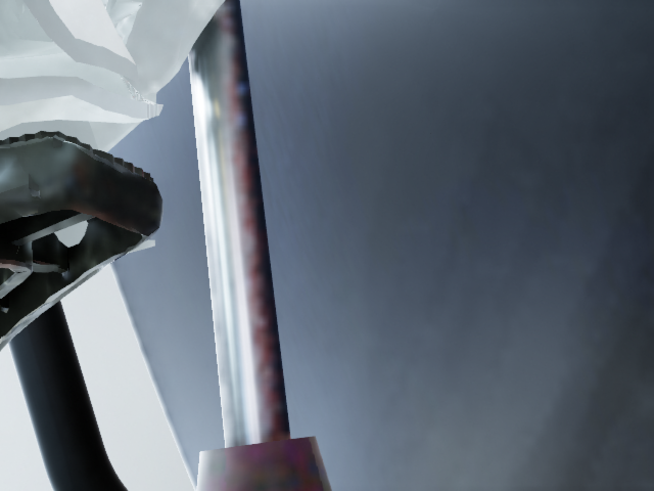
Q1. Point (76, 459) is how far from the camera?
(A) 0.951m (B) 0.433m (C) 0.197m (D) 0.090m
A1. (B)

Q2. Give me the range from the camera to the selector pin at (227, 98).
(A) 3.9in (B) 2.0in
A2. (A)

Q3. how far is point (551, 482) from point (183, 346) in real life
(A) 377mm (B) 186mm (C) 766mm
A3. (B)

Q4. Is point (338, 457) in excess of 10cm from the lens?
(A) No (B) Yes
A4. (B)

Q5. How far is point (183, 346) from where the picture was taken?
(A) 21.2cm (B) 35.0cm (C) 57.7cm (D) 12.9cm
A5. (B)

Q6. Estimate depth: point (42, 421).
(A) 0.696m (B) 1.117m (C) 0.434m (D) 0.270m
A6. (C)

